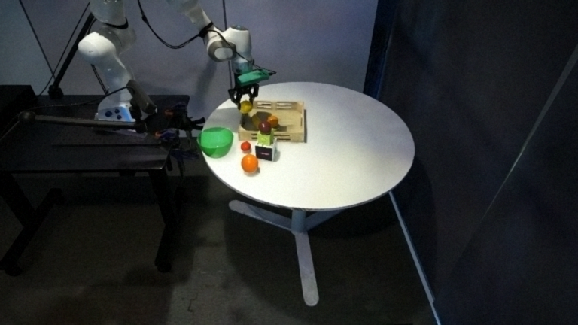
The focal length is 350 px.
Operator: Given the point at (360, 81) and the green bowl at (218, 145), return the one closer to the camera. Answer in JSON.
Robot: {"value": "green bowl at (218, 145)"}
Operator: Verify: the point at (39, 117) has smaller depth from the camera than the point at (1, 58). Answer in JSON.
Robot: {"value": true}
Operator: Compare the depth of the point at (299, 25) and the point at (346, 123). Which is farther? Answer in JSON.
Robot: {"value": "point at (299, 25)"}
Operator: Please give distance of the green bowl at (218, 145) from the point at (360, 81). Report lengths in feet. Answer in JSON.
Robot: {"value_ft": 4.7}
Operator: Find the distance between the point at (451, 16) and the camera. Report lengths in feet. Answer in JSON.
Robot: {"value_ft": 5.1}
